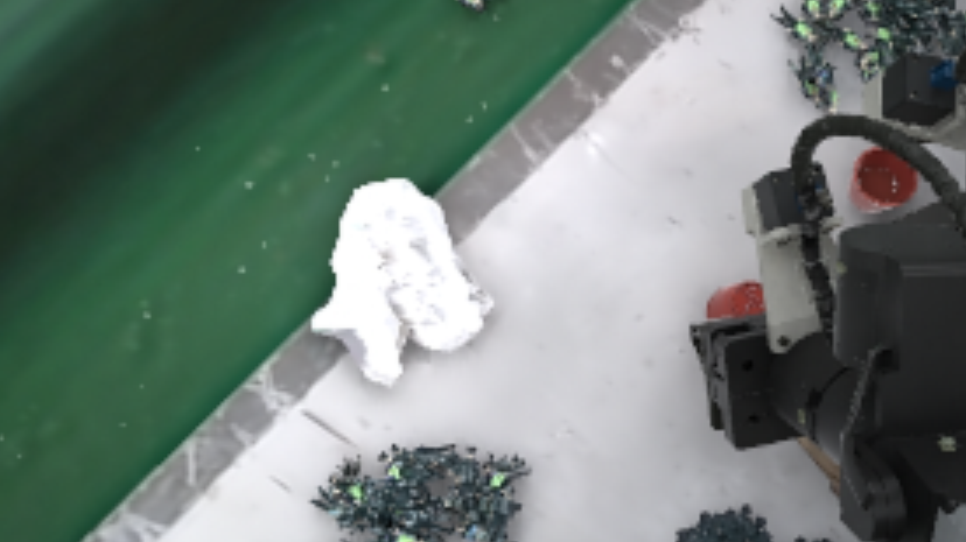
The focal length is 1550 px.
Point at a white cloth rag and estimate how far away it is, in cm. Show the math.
Location: (386, 291)
Edges: (315, 321), (450, 243)
Apparent size = sqrt((450 - 315)^2 + (321 - 243)^2) = 156 px
Physical size ≈ 9.6 cm
Depth = focal length * physical size / apparent size = 1550 * 9.6 / 156 = 95.4 cm
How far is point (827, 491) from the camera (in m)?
0.908
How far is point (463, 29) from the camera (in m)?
1.002
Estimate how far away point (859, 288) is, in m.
0.712
